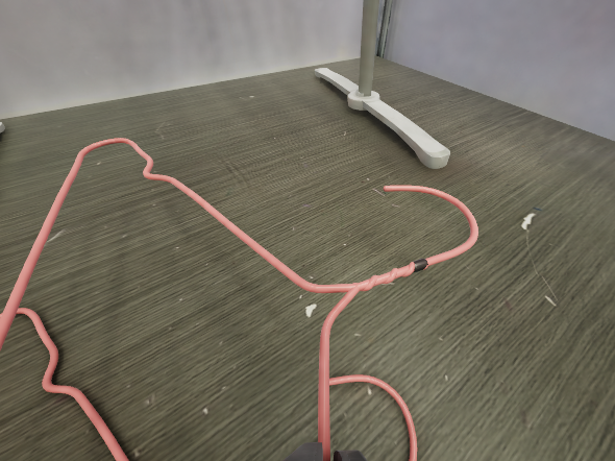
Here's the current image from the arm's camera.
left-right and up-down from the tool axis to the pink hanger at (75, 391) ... Left 14.3cm; down 4.6cm.
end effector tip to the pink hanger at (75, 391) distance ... 16.5cm.
